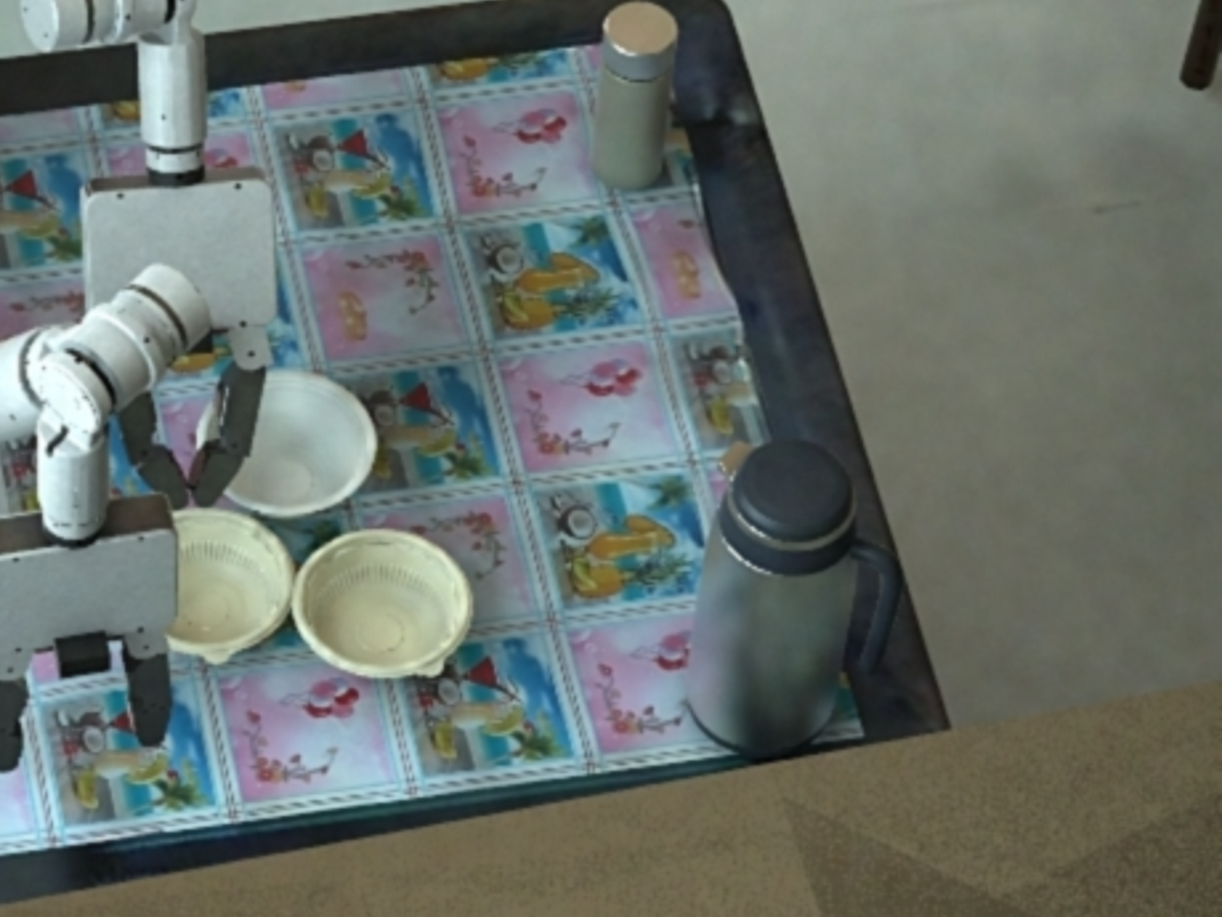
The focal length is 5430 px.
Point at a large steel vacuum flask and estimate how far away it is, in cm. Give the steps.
Pixel: (763, 692)
Edges: (698, 591), (894, 622)
Span in pixels = sqrt((894 - 698)^2 + (622 - 591)^2) = 198 px
Physical span: about 15.8 cm
Distance from the camera = focal length * physical span / span in pixels = 5430 * 15.8 / 198 = 433.3 cm
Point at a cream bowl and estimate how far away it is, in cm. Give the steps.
Pixel: (349, 596)
Edges: (292, 603), (472, 603)
Span in pixels = 472 - 292 = 180 px
Physical span: about 14.9 cm
Distance from the camera = focal length * physical span / span in pixels = 5430 * 14.9 / 180 = 449.5 cm
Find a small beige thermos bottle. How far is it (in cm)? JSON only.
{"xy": [630, 110], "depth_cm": 475.7}
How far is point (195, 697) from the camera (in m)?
4.49
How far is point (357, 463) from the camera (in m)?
4.60
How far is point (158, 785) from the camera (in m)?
4.44
